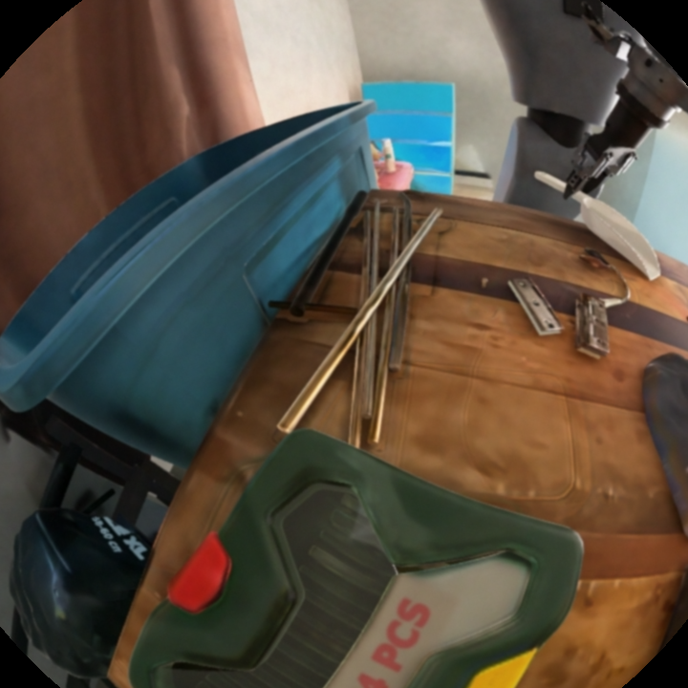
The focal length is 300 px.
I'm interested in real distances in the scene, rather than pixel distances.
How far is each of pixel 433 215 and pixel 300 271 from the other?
0.505 feet

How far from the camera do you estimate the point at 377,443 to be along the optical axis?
0.16 metres

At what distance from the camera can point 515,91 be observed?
0.31 metres

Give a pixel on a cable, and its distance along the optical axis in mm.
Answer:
(593, 259), 237 mm

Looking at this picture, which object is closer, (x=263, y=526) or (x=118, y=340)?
(x=263, y=526)

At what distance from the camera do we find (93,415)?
5.38 inches

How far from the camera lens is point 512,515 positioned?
92 millimetres

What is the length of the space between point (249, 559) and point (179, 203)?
0.73m

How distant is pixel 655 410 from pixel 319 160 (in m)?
0.36

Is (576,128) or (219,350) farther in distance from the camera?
(576,128)

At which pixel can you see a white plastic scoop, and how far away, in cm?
(604, 228), 25.8 cm

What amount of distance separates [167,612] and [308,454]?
0.334 ft

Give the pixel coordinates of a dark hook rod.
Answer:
(392, 358)

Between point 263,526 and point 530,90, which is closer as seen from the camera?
point 263,526

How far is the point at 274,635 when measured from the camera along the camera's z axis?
0.241 ft

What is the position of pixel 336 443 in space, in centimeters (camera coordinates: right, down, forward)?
(-0.3, 4.2, 12.3)

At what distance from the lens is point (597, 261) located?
0.769 ft

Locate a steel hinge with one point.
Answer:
[540,315]

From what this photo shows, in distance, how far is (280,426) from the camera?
162 millimetres

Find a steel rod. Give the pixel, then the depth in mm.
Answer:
[381,379], 182 mm

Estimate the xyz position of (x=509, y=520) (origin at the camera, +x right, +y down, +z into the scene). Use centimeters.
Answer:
(6.5, 6.8, 9.0)

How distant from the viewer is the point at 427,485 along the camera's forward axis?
0.11 m
